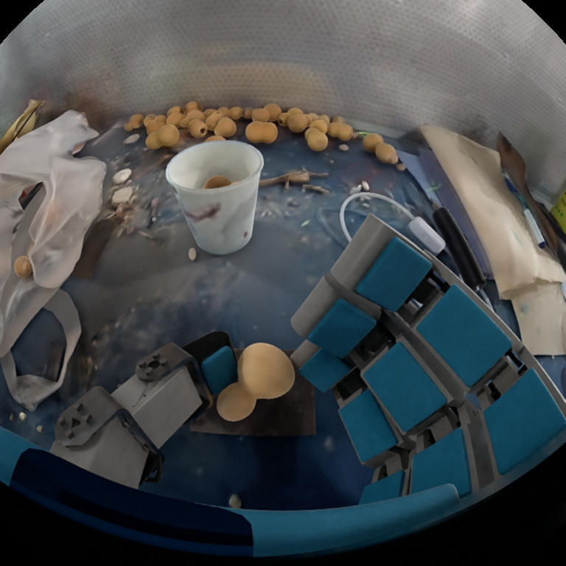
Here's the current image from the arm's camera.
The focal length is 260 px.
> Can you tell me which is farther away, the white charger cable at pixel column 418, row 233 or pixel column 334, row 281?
The white charger cable at pixel column 418, row 233
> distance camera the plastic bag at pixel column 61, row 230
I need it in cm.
Approximately 19.4 centimeters
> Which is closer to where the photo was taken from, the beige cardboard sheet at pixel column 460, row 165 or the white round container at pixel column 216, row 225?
The white round container
